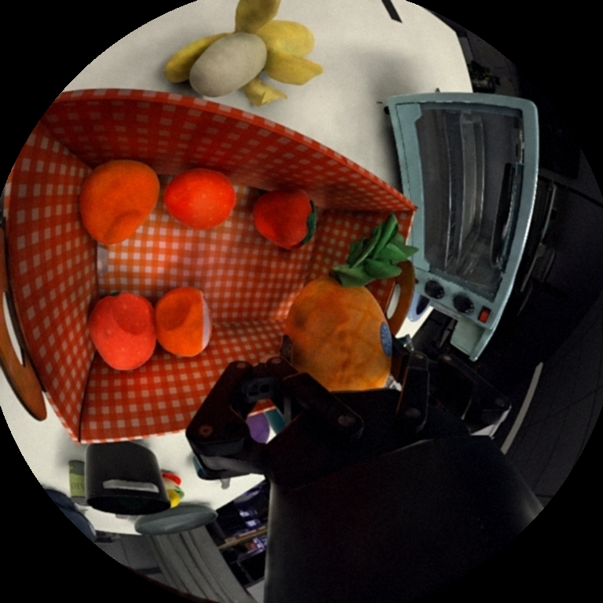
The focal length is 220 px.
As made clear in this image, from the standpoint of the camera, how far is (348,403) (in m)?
0.084

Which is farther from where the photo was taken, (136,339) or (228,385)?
(136,339)

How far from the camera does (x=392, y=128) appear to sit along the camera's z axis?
230mm

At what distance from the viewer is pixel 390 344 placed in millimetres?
140

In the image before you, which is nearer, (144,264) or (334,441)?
(334,441)

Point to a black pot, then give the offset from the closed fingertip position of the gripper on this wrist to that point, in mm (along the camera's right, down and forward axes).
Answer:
[140,478], offset (-204, 162, -32)

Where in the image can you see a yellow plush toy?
(217, 78)

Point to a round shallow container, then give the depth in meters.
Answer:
(191,512), 0.294 meters

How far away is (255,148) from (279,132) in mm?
20

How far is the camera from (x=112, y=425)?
8.6 centimetres

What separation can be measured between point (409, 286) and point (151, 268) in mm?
203

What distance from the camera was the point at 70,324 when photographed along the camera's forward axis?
0.079 metres

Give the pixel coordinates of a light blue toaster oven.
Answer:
(472, 134)

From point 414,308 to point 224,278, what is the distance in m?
0.370

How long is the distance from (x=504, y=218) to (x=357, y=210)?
15.2cm

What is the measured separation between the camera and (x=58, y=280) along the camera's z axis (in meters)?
0.065

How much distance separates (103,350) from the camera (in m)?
0.098

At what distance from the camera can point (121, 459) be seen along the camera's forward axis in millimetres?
139

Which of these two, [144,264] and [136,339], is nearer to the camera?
[136,339]

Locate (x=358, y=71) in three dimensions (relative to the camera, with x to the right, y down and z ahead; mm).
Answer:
(71, -287, 158)

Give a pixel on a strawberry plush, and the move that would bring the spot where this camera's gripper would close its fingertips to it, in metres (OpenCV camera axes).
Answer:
[278,216], offset (-0.045, -0.092, -0.022)

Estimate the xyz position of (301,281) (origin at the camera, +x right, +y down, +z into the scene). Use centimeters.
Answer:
(0.0, -2.2, 24.4)
